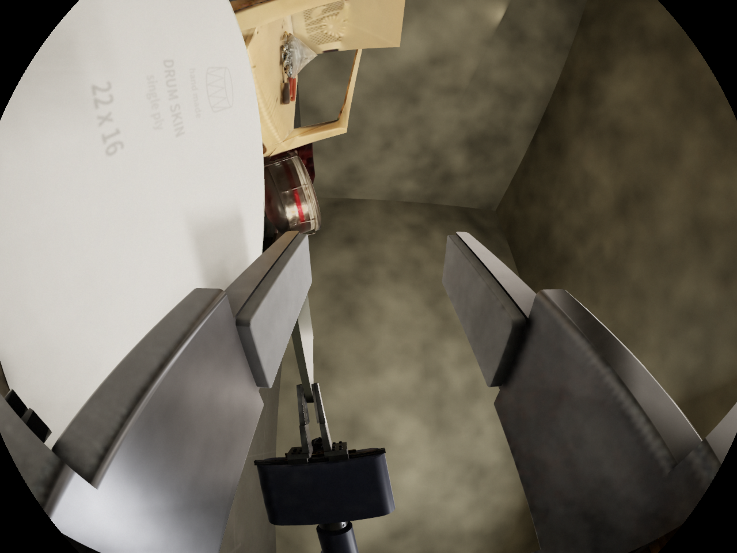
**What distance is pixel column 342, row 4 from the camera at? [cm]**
58.4 centimetres.

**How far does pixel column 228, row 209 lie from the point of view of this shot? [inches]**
13.1 inches.

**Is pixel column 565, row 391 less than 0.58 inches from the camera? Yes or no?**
No.

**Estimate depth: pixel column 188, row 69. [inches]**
7.4 inches.

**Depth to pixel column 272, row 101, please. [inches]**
25.5 inches.

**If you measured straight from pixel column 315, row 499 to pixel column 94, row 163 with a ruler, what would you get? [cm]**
37.7 centimetres.

